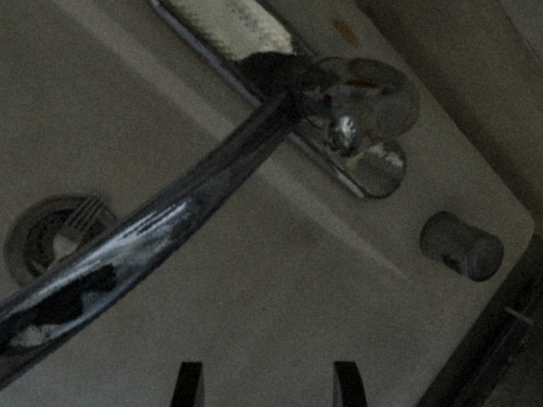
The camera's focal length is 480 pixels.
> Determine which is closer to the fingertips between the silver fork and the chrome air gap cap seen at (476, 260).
The chrome air gap cap.
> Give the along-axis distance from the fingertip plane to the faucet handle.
Around 0.031 meters.
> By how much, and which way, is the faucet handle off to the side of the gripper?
Right 0.037 meters.
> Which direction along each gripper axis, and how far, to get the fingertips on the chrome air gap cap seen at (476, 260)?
Right 0.166 meters, then down 0.048 meters, then forward 0.218 meters.
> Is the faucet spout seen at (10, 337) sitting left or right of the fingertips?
Left.
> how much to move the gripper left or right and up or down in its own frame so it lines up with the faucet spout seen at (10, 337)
Left 0.087 meters, then up 0.014 meters.
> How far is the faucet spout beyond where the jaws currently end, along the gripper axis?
Around 0.007 meters.
